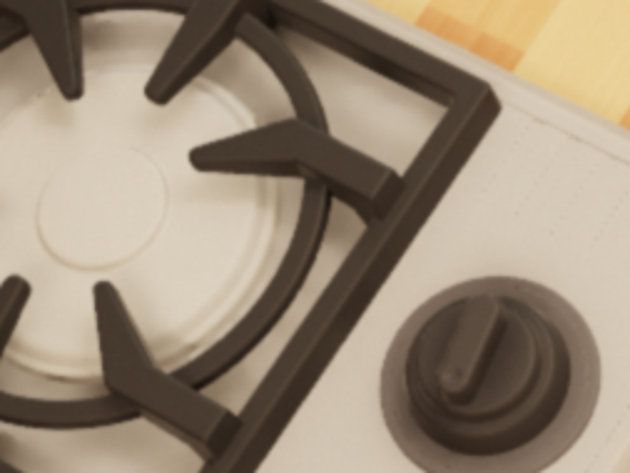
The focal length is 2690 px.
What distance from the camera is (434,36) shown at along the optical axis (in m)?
0.626

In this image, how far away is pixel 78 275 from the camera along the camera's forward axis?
611 mm

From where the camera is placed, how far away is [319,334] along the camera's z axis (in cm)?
58.3

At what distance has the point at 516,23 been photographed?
2.062 ft

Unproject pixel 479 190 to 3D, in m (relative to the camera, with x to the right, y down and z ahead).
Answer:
(0.037, -0.010, 0.599)

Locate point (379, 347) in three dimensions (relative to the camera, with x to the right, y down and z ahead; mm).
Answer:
(14, 24, 589)

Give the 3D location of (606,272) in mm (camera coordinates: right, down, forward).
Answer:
(63, 8, 582)

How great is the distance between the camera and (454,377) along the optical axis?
55.8 cm

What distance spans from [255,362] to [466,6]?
4.05 inches

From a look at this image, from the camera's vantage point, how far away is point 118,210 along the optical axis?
612 millimetres

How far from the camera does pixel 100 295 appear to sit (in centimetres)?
59.2

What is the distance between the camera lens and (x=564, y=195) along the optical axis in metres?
0.593

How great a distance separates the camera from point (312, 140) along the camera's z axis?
594mm
